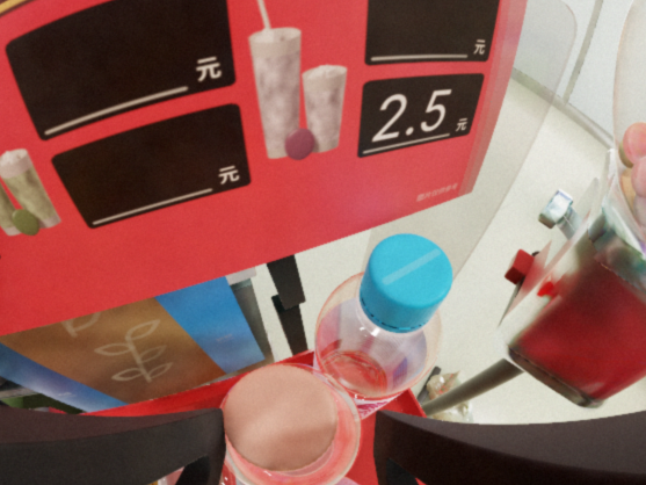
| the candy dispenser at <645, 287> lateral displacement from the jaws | Right: 0.228 m. |
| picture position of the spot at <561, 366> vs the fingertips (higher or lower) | Higher. |
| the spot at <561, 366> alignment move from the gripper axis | Right: 0.238 m, down: 0.070 m. |
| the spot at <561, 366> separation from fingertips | 0.292 m. |
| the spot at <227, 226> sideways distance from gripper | Left: 0.019 m. |
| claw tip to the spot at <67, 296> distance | 0.078 m. |
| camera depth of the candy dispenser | 0.127 m. |
